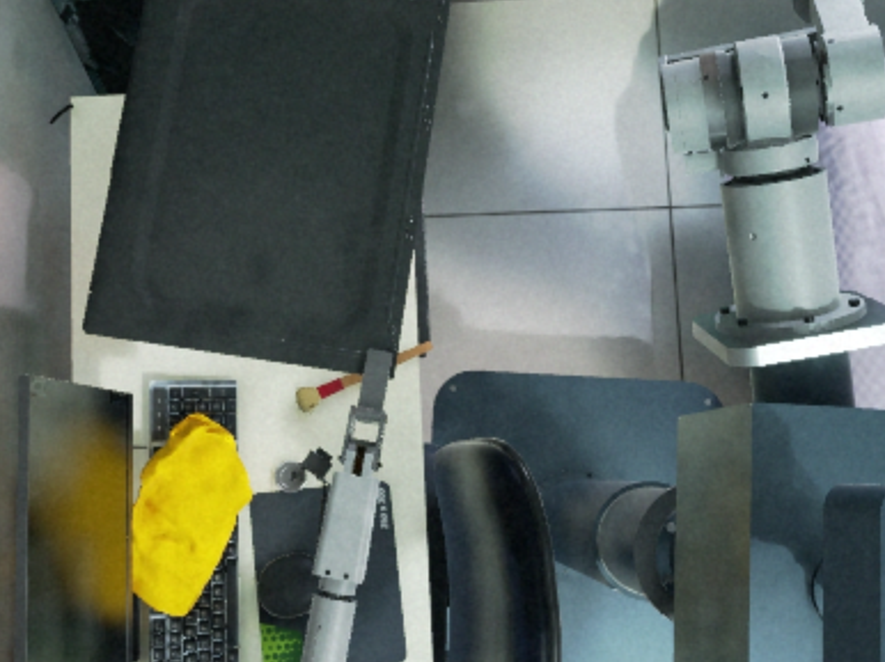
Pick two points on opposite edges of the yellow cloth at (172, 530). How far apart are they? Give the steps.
Actual size ~ 24.9 cm
Edges: (138, 597), (224, 430)
Size in the image = sqrt((224 - 138)**2 + (597 - 430)**2) = 188 px
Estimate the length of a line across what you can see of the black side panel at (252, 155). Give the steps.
Actual size ~ 30.6 cm
Edges: (117, 135), (423, 181)
Size in the image = sqrt((423 - 117)**2 + (181 - 135)**2) = 309 px
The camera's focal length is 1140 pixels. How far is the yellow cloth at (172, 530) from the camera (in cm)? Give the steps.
Distance = focal length * actual size / size in the image = 1140 * 24.9 / 188 = 151.0 cm
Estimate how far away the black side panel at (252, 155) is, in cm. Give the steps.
Distance = focal length * actual size / size in the image = 1140 * 30.6 / 309 = 112.9 cm
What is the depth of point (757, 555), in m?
0.847
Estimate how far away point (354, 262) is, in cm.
109.7
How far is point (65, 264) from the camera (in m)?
1.892
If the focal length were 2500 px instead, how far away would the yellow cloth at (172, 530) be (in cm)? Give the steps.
Distance = focal length * actual size / size in the image = 2500 * 24.9 / 188 = 331.1 cm
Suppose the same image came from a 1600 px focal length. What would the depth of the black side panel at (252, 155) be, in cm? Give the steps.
Distance = focal length * actual size / size in the image = 1600 * 30.6 / 309 = 158.4 cm
